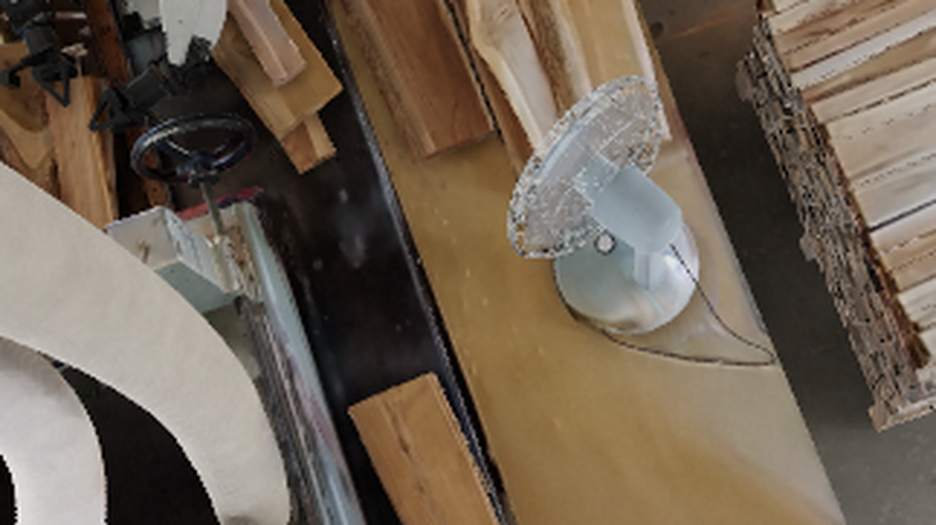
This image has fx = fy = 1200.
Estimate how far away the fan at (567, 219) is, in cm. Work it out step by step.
Actual size ≈ 26.1 cm
Endpoints: (509, 234), (669, 195)
Size in the image = √((669 - 509)² + (234 - 195)²) = 165 px
Depth = focal length × actual size / size in the image = 1200 × 26.1 / 165 = 189.8 cm
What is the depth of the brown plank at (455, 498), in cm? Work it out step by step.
Actual size ≈ 16.7 cm
Endpoints: (403, 522), (486, 485)
Size in the image = √((486 - 403)² + (522 - 485)²) = 91 px
Depth = focal length × actual size / size in the image = 1200 × 16.7 / 91 = 220.2 cm
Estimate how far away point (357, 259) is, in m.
2.311
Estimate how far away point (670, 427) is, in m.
2.248
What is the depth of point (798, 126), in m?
2.968
